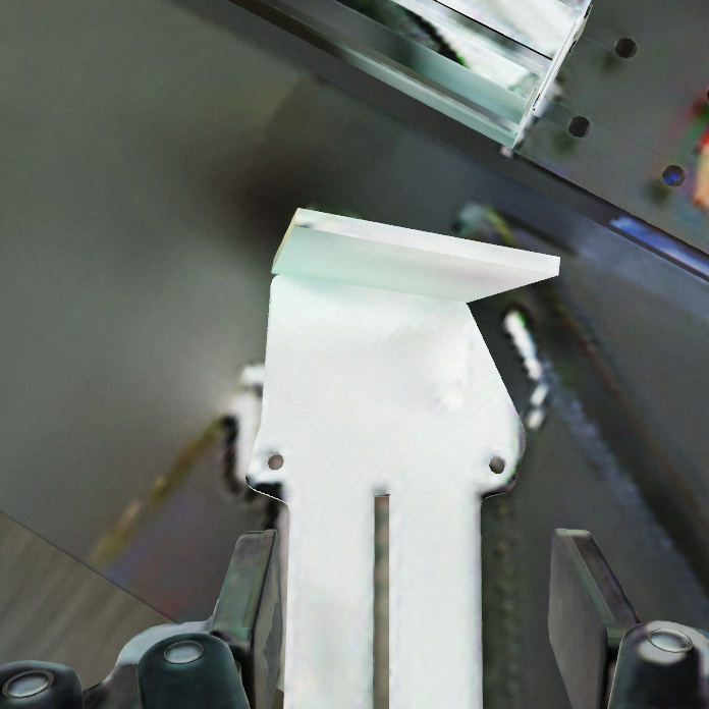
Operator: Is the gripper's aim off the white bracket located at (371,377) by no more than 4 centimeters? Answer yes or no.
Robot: yes
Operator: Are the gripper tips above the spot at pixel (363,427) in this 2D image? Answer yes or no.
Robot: No.
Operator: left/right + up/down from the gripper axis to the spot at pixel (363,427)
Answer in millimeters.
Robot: It's 11 millimeters left and 11 millimeters up.
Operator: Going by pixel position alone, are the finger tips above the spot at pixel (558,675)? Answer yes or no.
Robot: Yes.
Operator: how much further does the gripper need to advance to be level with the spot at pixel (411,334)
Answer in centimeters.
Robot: 5.7 centimeters.
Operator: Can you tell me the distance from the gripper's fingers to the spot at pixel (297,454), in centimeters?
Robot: It measures 5.1 centimeters.
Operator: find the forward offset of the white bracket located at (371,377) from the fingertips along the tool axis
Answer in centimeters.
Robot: Still 5.2 centimeters.
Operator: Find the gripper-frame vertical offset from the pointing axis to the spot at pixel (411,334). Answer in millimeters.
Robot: Move the gripper 30 millimeters up.
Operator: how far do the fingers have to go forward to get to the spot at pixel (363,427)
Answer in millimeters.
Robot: About 47 millimeters, forward only.
